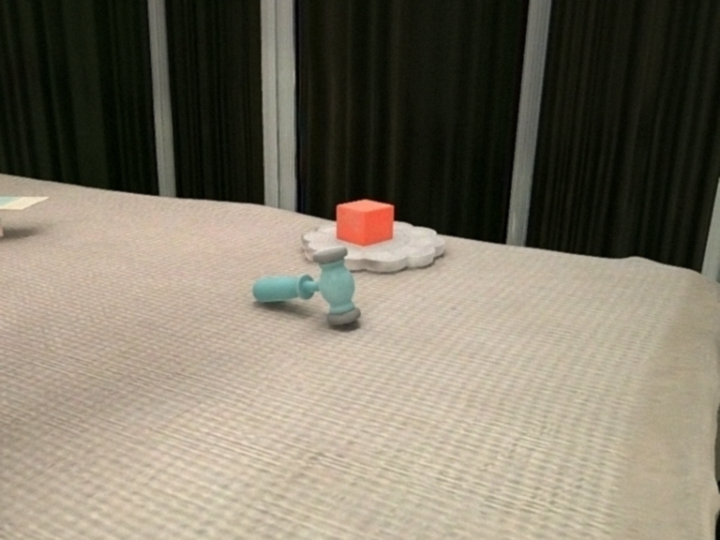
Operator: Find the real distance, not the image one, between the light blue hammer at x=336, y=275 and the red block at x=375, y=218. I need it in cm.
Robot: Roughly 22.8 cm in a straight line.
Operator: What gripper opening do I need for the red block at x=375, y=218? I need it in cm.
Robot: Around 7.2 cm, I'd say.
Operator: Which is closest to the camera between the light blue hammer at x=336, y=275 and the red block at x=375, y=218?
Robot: The light blue hammer is nearer.
